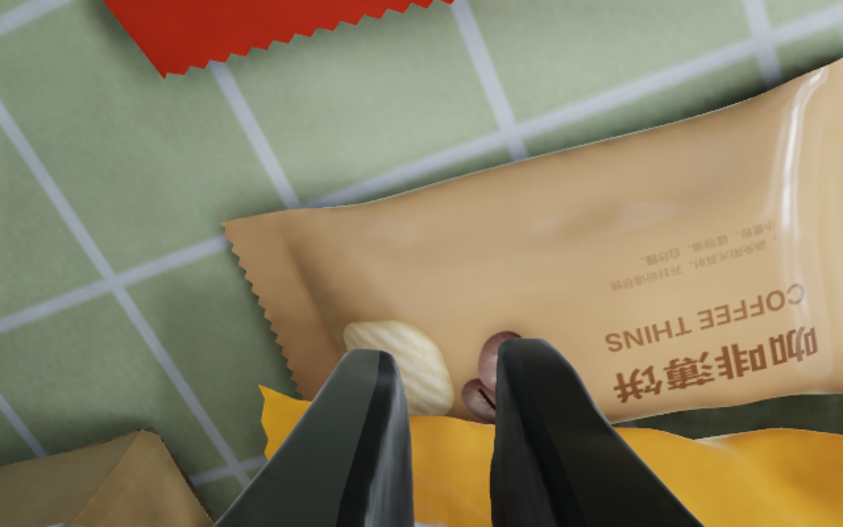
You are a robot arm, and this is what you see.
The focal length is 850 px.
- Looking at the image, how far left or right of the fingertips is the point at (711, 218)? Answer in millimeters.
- About 39 millimeters to the right, I think.
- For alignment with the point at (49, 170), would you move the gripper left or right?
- The point at (49, 170)? left.
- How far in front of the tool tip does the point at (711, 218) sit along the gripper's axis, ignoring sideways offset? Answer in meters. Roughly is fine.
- Close to 0.03 meters.
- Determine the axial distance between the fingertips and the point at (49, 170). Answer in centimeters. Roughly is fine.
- 6 centimeters from the fingertips.
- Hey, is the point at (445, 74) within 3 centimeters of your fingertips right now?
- no
